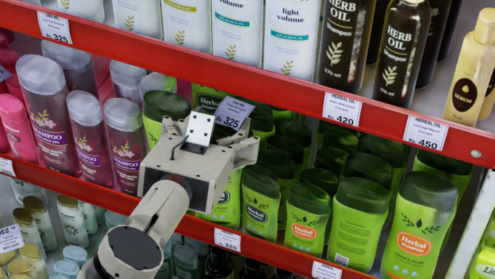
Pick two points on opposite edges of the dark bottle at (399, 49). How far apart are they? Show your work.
Physical size ≈ 4.3 cm
Edges: (379, 45), (422, 55)
Size in the image = √((422 - 379)² + (55 - 45)²) = 44 px
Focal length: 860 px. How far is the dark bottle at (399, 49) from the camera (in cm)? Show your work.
Depth = focal length × physical size / size in the image = 860 × 4.3 / 44 = 84.0 cm
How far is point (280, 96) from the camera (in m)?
0.936
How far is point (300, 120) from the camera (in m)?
1.307
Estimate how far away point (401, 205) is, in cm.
101.4
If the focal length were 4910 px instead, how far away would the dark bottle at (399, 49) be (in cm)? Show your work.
Depth = focal length × physical size / size in the image = 4910 × 4.3 / 44 = 479.8 cm
